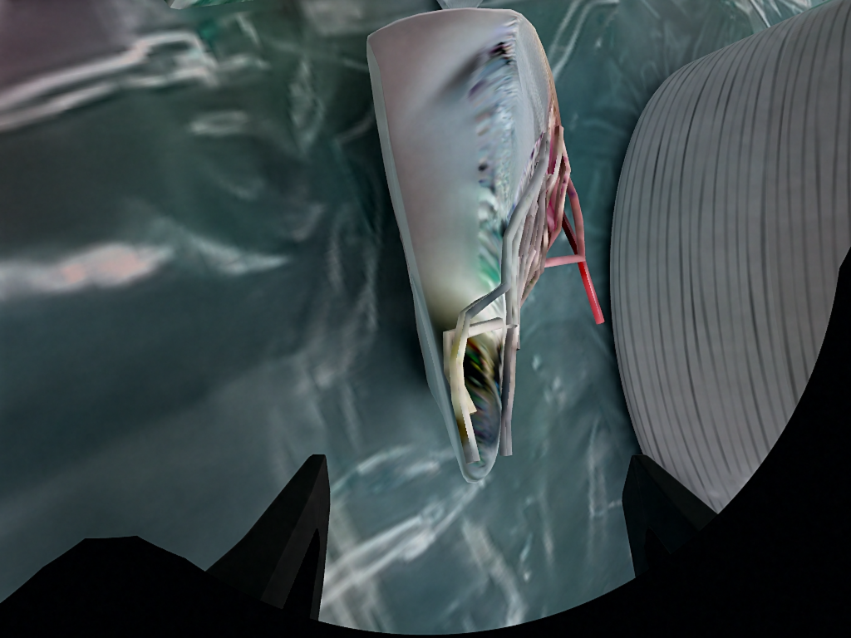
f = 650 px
Prompt: Distance, please: fingertips to the surface at (252, 259). Report lengths in cm.
Response: 10.6

Prompt: how much further does the gripper need to advance to be level with the surface at (43, 107)
Report lengths in cm.
Response: 7.7

Prompt: Should the end effector go left or right so it's aligned with the surface at (43, 107)?
Response: left

Prompt: am i left of the surface at (286, 173)
Reply YES or NO.
Response: NO

Prompt: Measured only along the gripper's pointing direction, how far away from the fingertips is the surface at (286, 173) (cm)?
Response: 10.9

